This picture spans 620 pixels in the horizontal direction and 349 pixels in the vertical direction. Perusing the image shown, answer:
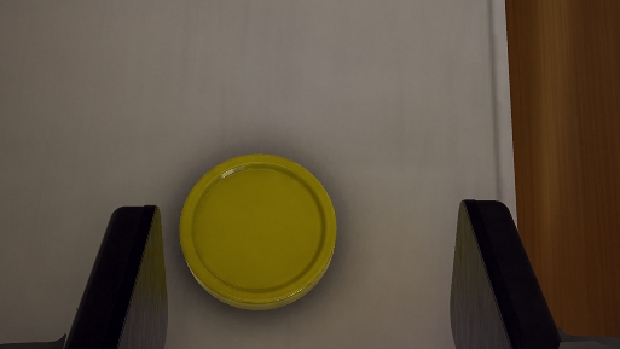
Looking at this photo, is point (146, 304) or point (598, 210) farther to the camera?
point (598, 210)

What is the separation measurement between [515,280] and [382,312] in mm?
80

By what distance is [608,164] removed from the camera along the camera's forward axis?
0.891m

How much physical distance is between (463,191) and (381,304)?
0.102 feet

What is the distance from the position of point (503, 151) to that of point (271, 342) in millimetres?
66

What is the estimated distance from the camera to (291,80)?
0.665ft

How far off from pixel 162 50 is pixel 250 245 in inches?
2.08

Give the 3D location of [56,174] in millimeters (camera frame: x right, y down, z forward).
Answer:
(-55, 0, 193)

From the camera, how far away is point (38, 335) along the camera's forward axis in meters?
0.181

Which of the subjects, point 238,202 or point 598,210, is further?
point 598,210

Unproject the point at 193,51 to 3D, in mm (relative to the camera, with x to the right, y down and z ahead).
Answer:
(-26, -28, 205)

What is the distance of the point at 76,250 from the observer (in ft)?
0.614

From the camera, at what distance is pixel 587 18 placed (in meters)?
0.949

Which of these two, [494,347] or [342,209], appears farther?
[342,209]

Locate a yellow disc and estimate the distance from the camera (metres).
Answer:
(251,252), 0.182 metres

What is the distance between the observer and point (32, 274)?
185 millimetres

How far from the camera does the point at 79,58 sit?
203mm

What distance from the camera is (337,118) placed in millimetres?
200
